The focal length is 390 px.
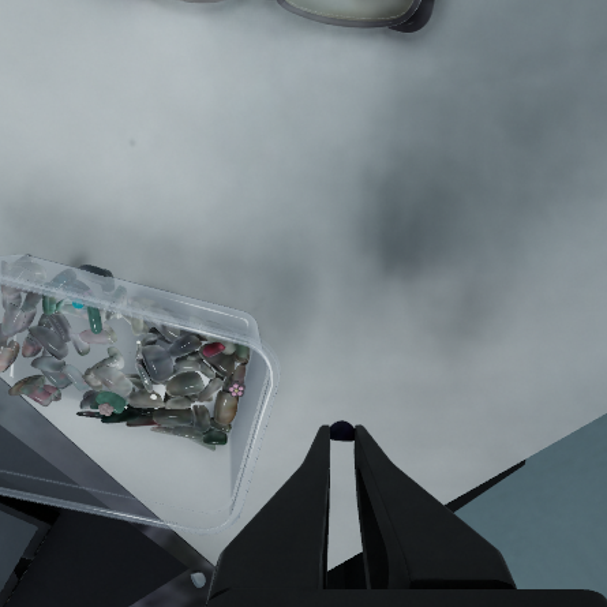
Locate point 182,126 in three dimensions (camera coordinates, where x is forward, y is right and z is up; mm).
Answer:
(183, -57, 85)

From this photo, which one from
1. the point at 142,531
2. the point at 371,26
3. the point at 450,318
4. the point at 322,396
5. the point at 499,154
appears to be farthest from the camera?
the point at 142,531

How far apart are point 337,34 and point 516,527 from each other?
59.81 inches

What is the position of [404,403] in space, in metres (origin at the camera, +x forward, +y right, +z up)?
(0.233, 0.061, -0.059)

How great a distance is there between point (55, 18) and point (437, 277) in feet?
0.710

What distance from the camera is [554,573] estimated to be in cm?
131.5

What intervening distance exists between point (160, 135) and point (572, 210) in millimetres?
209

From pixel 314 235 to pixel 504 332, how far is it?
120 millimetres

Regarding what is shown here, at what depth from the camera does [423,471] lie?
0.819 feet

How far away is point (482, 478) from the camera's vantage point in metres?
0.250

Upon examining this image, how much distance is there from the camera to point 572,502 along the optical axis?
1209mm

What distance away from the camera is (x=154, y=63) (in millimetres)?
174

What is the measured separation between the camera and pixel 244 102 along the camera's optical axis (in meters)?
0.178

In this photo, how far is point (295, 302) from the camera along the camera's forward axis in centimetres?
21.3

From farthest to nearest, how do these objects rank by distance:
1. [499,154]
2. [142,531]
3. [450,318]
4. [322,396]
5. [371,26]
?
[142,531]
[322,396]
[450,318]
[499,154]
[371,26]

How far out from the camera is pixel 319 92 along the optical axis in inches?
6.90

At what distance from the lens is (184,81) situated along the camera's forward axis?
0.176 m

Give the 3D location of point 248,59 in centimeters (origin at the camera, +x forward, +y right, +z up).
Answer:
(17.2, -2.4, 11.2)

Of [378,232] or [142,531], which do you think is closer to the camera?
[378,232]

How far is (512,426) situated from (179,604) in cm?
26.5

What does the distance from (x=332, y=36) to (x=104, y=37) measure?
102 mm

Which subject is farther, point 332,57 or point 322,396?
point 322,396

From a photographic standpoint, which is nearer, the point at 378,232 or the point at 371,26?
the point at 371,26
